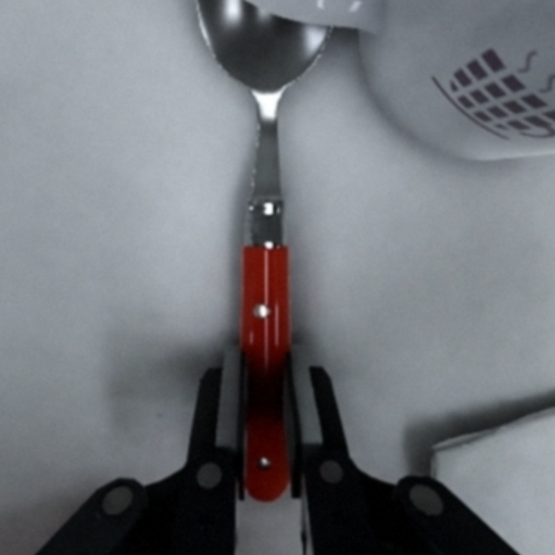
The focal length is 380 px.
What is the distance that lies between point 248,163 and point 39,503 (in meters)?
0.14

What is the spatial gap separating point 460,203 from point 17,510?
0.620 ft

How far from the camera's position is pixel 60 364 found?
0.13 meters

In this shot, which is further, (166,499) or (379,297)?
(379,297)

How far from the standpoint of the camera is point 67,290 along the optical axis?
0.402 ft

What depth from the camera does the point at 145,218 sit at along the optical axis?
11.8cm

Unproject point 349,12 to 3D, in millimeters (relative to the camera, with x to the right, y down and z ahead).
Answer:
(18, -67, 89)

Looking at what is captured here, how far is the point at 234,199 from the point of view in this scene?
0.12 meters

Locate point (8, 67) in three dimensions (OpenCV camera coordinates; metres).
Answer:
(-0.083, -0.065, 0.104)

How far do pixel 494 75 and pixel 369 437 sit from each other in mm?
119

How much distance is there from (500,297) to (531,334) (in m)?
0.02

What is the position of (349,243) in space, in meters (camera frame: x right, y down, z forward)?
(0.023, -0.013, 0.125)

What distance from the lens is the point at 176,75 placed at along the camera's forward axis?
0.354 feet

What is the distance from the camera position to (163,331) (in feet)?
0.42

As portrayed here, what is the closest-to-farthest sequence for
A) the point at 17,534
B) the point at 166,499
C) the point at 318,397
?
1. the point at 166,499
2. the point at 318,397
3. the point at 17,534

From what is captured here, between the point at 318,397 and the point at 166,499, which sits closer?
the point at 166,499

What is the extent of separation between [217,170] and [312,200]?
32 millimetres

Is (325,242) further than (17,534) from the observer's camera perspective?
No

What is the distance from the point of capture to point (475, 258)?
5.07 inches

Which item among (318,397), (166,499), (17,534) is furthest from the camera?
(17,534)

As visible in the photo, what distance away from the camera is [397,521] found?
8.6 cm

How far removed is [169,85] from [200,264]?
0.06 m

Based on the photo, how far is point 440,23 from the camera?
6.8 centimetres
